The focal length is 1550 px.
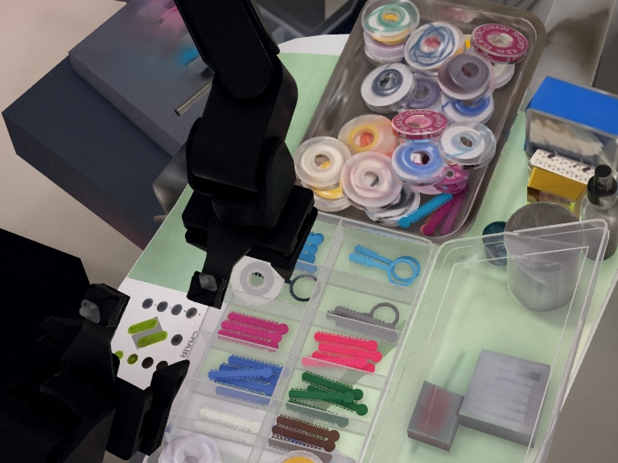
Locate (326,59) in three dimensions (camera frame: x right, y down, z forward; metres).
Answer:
(0.018, -0.178, 1.598)

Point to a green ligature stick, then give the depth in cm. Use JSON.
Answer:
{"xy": [356, 392], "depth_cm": 138.5}

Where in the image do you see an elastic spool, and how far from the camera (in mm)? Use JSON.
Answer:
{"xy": [426, 171], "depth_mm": 1459}

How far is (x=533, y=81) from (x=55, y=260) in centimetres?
76.8

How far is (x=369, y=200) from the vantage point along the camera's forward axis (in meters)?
1.46

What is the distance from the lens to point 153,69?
2131mm

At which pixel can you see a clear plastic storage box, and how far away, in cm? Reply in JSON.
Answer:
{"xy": [478, 352], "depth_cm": 131.3}

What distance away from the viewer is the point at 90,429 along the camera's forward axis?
1.13 m

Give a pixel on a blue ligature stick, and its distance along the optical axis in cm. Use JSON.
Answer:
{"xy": [248, 362], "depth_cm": 141.3}

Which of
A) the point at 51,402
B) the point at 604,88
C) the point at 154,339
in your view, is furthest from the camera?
the point at 604,88

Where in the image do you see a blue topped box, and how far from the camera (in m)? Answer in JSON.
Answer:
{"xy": [596, 137], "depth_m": 1.401}

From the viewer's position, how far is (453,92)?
1.49 metres

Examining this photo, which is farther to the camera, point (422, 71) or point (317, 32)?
point (317, 32)

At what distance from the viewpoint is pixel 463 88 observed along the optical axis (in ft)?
4.90

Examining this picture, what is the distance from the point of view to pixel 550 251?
4.354 feet

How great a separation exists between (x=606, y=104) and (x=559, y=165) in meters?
0.08

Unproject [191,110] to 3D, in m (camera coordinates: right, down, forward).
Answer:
(-0.157, -0.163, 2.080)

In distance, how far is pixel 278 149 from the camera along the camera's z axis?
1.26 metres

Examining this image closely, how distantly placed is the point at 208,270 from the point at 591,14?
79.0cm

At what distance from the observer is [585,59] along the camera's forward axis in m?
1.86

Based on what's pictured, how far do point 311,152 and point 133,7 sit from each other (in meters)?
0.78

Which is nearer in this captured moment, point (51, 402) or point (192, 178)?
point (51, 402)

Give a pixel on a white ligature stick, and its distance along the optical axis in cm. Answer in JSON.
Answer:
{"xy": [240, 424], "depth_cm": 138.2}
